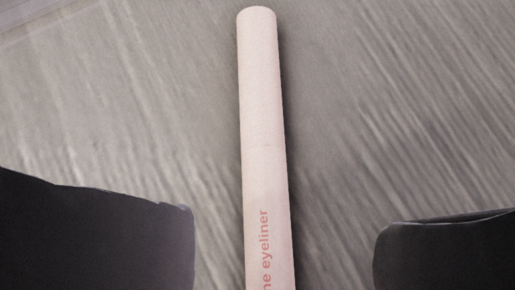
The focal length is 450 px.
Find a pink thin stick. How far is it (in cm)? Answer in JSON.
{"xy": [269, 187], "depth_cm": 11.4}
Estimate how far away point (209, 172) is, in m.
0.128
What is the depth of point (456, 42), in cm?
14.7
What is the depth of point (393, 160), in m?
0.132
